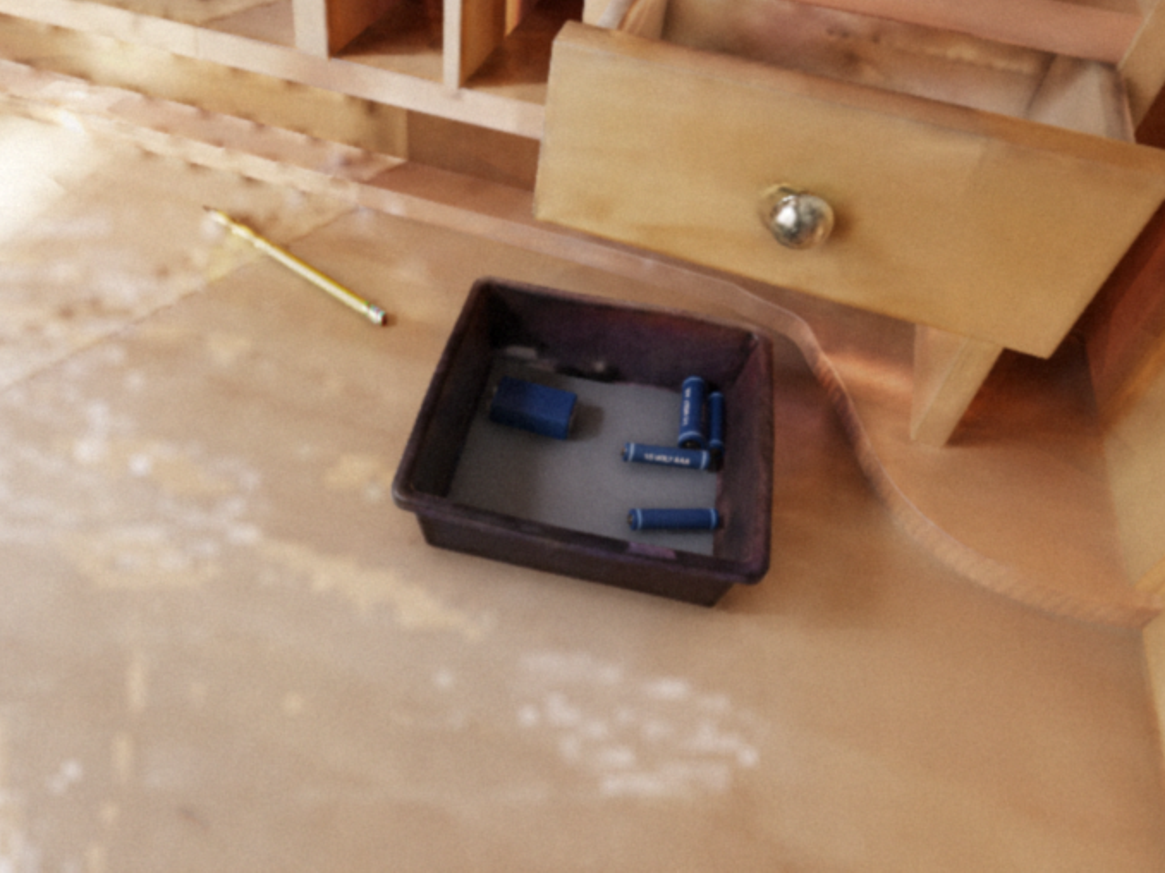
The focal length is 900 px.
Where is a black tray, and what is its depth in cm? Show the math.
Position in the image: (516, 475)
Endpoints: (422, 399), (772, 475)
Span in the image = sqrt((772 - 422)^2 + (475 - 399)^2) = 358 px
Physical span ≈ 17.2 cm
Distance from the camera = focal length * physical span / span in the image = 900 * 17.2 / 358 = 43.2 cm
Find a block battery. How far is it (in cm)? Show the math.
Position in the image: (538, 416)
Endpoints: (491, 396), (573, 418)
Span in the image = sqrt((573 - 491)^2 + (418 - 396)^2) = 85 px
Physical span ≈ 4.7 cm
Distance from the camera = focal length * physical span / span in the image = 900 * 4.7 / 85 = 49.8 cm
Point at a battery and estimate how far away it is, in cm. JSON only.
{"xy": [691, 427], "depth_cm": 49.1}
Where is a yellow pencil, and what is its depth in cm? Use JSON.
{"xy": [289, 260], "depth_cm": 59.0}
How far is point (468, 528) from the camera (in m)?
0.416
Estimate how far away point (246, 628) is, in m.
0.409
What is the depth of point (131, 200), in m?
0.635
